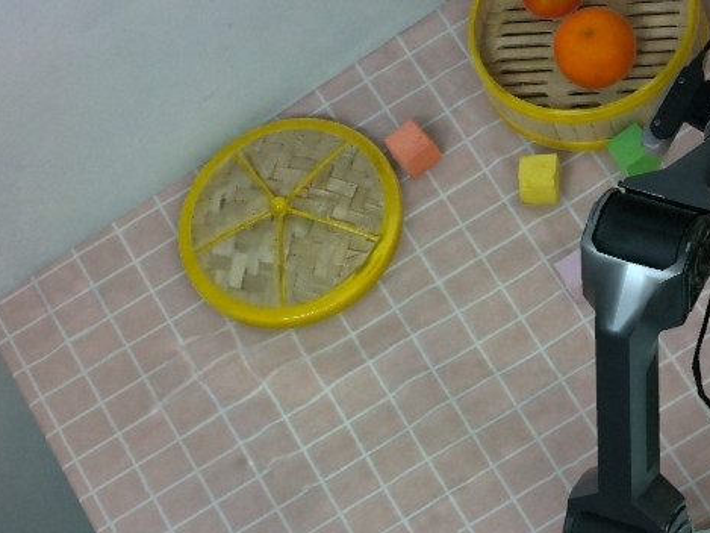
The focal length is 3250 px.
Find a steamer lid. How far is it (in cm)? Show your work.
Location: (298, 193)
Edges: (188, 275), (393, 172)
Size in pixels = sqrt((393 - 188)^2 + (275 - 172)^2) = 229 px
True size: about 21.9 cm
Distance from the camera = focal length * true size / size in pixels = 3250 * 21.9 / 229 = 310.8 cm
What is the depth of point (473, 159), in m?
3.10
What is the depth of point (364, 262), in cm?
305.4
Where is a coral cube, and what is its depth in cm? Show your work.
Location: (412, 159)
Edges: (396, 129), (429, 169)
Size in pixels = sqrt((429 - 396)^2 + (169 - 129)^2) = 52 px
True size: about 5.0 cm
Distance from the camera = focal length * true size / size in pixels = 3250 * 5.0 / 52 = 312.5 cm
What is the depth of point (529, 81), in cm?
308.7
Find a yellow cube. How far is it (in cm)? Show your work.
Location: (535, 173)
Edges: (539, 154), (539, 204)
Size in pixels = 204 - 154 = 50 px
True size: about 4.7 cm
Distance from the camera = focal length * true size / size in pixels = 3250 * 4.7 / 50 = 305.5 cm
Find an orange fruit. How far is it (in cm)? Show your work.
Location: (597, 32)
Edges: (552, 47), (635, 47)
Size in pixels = 635 - 552 = 83 px
True size: about 7.7 cm
Distance from the camera = focal length * true size / size in pixels = 3250 * 7.7 / 83 = 301.5 cm
